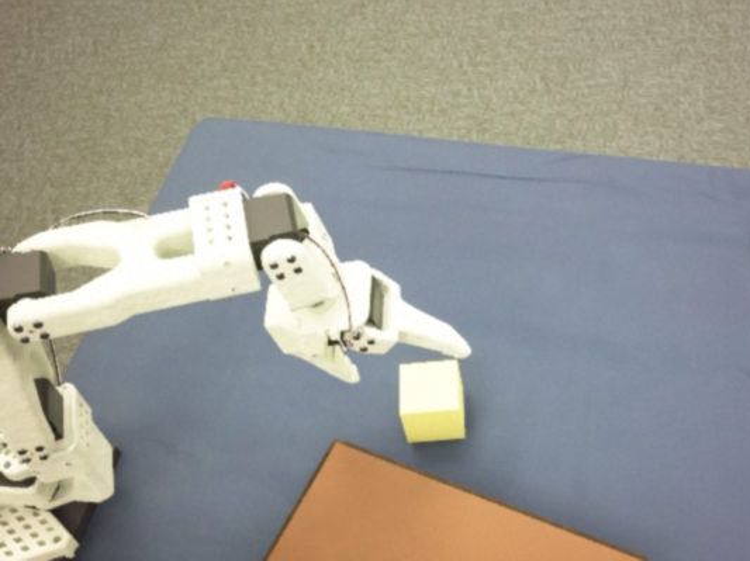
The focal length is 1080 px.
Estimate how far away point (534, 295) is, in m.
0.823
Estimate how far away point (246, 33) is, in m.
2.212
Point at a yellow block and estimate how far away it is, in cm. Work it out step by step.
Pixel: (436, 385)
Edges: (428, 363), (434, 439)
Size in pixels = sqrt((434 - 428)**2 + (439 - 363)**2) = 76 px
Physical size ~ 5.4 cm
Distance = focal length * physical size / size in pixels = 1080 * 5.4 / 76 = 76.7 cm
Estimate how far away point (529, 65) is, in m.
2.057
